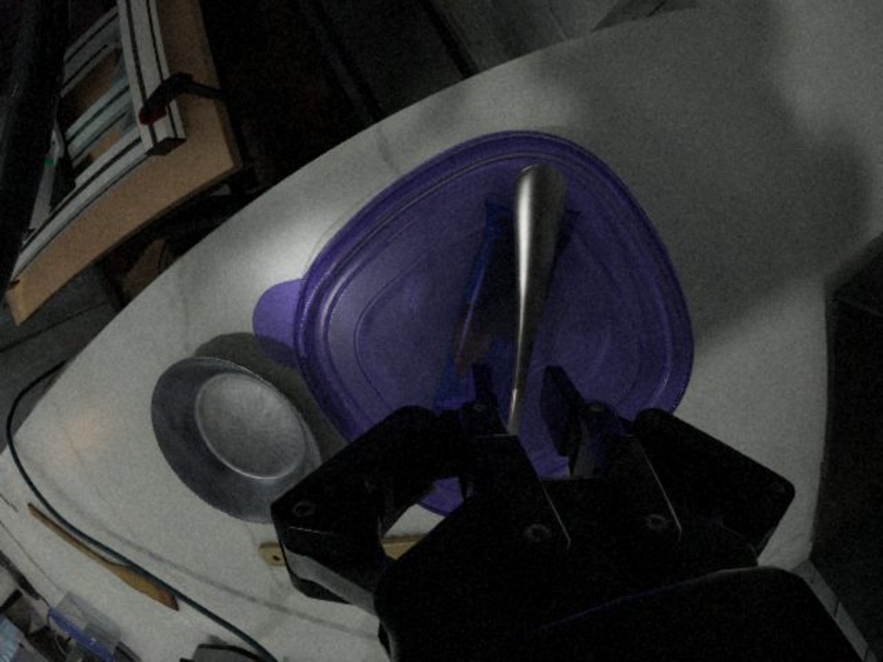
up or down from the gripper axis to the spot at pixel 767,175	Up.
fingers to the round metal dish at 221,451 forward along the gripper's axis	6.9 cm.
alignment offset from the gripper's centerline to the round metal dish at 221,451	19.7 cm left, 9.4 cm down.
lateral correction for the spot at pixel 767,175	Right.
